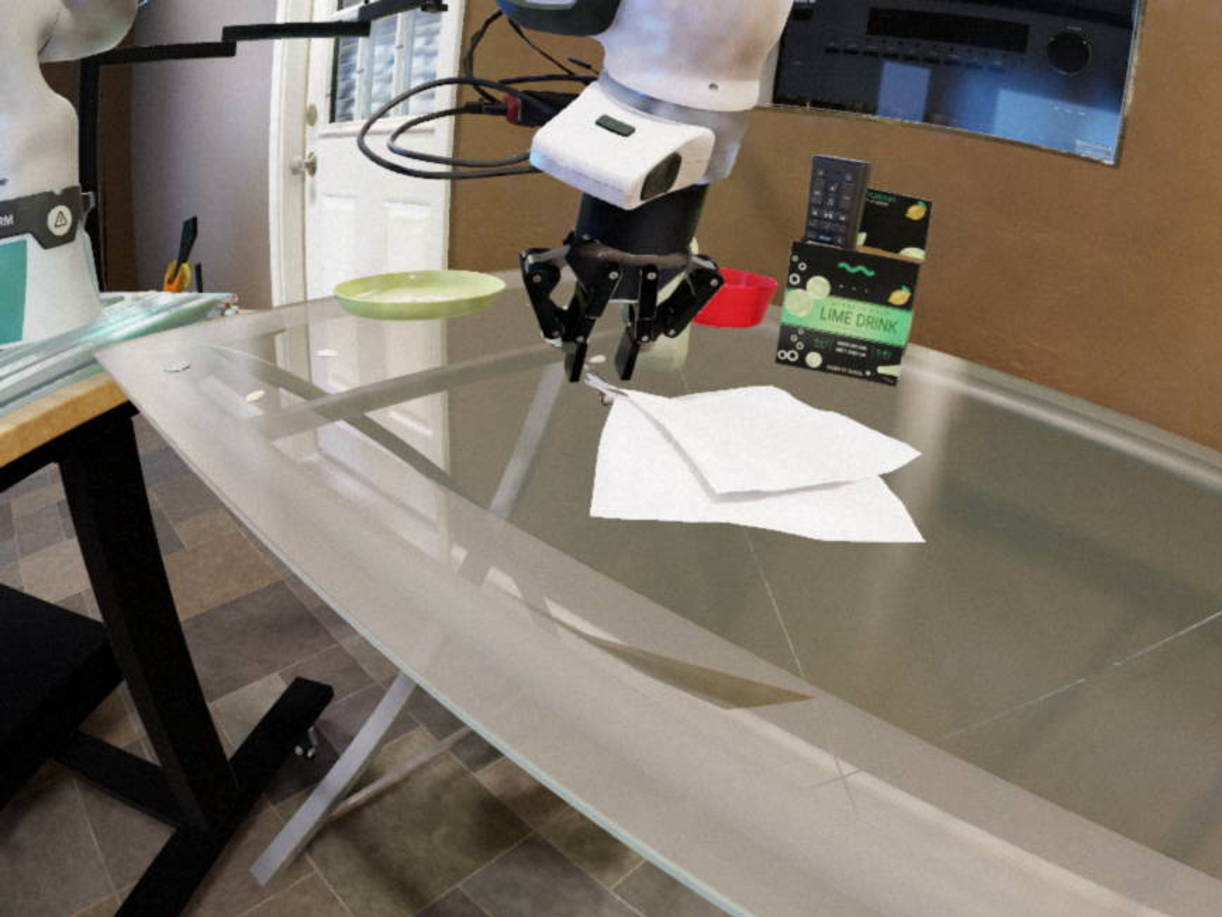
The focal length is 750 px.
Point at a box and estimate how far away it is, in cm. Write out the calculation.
Position in the image: (870, 289)
Edges: (788, 268), (917, 294)
Apparent span = sqrt((917 - 788)^2 + (294 - 268)^2) = 132 px
Real span ≈ 11.2 cm
Distance from the camera = focal length * real span / apparent span = 750 * 11.2 / 132 = 63.6 cm
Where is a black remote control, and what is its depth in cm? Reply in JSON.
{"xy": [834, 213], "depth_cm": 59.0}
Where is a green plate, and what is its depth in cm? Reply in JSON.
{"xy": [469, 293], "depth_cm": 77.1}
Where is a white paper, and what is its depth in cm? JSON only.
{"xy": [759, 445], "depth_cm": 43.3}
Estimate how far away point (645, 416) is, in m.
0.417
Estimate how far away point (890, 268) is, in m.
0.591
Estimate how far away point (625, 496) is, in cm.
36.8
